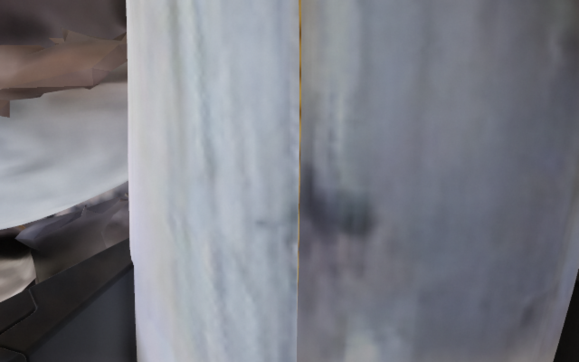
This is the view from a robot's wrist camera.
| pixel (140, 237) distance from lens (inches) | 3 |
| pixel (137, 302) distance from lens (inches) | 3 |
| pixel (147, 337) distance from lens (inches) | 3 |
